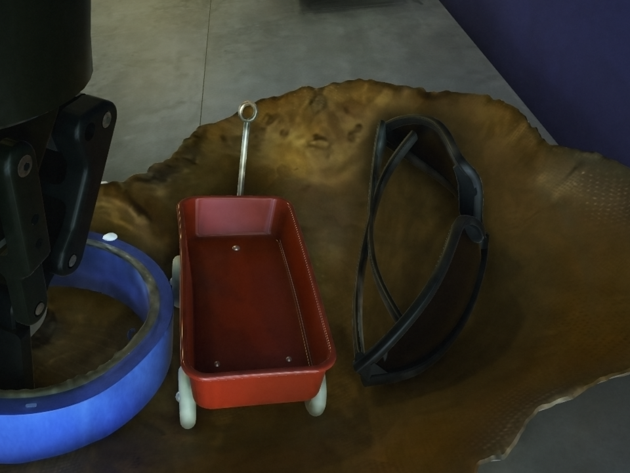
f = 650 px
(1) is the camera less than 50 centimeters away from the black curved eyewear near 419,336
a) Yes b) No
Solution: a) Yes
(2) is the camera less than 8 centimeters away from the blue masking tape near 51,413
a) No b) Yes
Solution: a) No
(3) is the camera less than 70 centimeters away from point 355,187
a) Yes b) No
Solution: a) Yes
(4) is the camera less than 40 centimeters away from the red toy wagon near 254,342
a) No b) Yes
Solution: b) Yes
